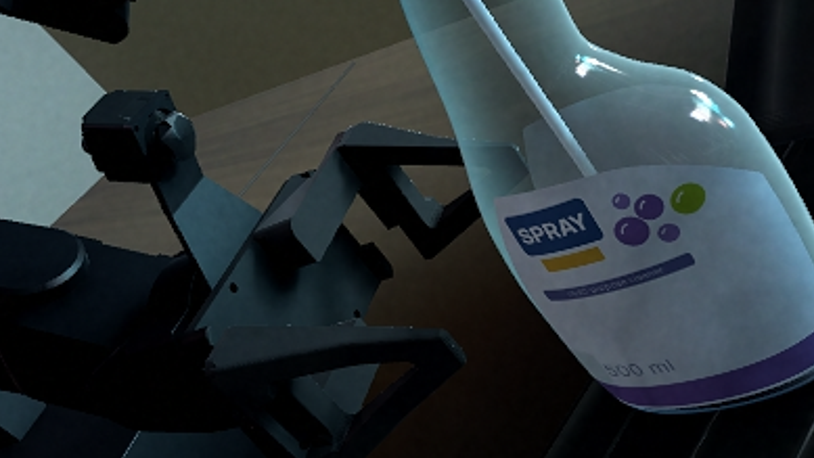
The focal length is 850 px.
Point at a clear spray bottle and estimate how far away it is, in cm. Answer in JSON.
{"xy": [708, 308], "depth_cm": 25.4}
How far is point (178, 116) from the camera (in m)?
0.30
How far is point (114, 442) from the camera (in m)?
0.74
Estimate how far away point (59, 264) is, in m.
0.37
